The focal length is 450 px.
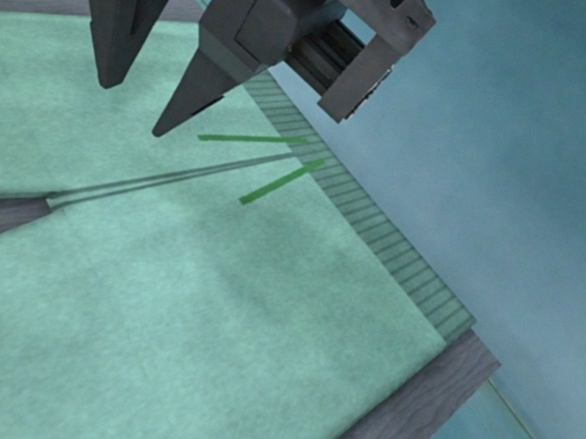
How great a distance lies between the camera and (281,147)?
0.28m

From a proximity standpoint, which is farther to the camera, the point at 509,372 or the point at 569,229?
the point at 509,372

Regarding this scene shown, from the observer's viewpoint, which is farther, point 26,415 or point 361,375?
point 361,375

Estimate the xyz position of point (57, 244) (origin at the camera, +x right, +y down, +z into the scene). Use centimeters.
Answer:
(-9.5, 1.0, 17.9)

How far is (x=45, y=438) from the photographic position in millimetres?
138

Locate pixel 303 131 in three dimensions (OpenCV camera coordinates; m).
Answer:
(0.007, -0.059, 0.296)

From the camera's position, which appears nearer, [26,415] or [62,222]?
[26,415]

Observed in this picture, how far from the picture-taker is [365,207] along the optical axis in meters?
0.27

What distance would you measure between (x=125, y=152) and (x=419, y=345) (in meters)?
0.17

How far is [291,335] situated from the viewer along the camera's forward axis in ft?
0.64

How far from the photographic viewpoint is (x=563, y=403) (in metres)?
0.33

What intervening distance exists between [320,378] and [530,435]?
0.25 m

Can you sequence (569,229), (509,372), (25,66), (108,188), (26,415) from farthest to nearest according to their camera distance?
(509,372) > (569,229) > (25,66) > (108,188) > (26,415)

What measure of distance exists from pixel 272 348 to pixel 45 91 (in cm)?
17.3

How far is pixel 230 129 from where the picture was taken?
0.27 meters

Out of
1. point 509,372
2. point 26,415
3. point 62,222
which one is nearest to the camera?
point 26,415

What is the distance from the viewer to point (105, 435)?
0.474ft

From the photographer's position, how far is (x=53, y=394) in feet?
0.48

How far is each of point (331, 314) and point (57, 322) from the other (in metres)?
0.11

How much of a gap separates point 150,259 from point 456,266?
0.27 m

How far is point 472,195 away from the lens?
35.9 centimetres

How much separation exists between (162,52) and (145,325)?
0.19 metres

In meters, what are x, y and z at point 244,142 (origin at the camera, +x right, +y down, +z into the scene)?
(-0.029, -0.046, 0.265)
